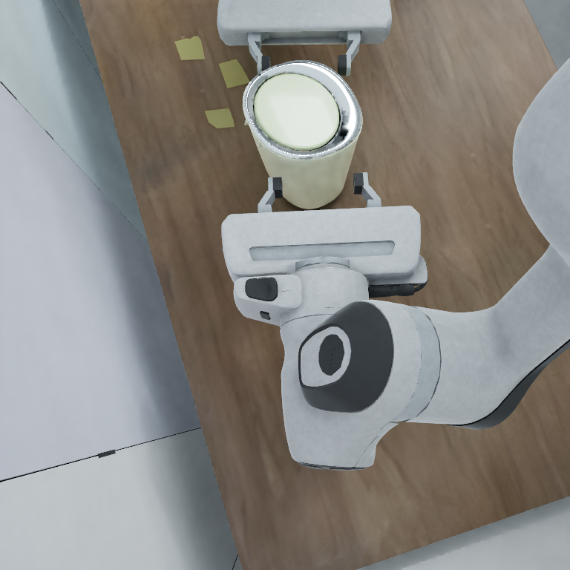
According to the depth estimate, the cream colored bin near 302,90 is 64 centimeters from the camera.
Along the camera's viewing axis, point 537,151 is 31 centimeters out.
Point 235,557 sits 103 centimeters from the camera.
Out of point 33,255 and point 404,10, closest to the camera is point 33,255.
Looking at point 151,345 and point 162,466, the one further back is point 151,345.
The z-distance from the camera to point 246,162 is 78 centimeters.
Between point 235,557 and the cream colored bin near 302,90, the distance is 79 centimeters.
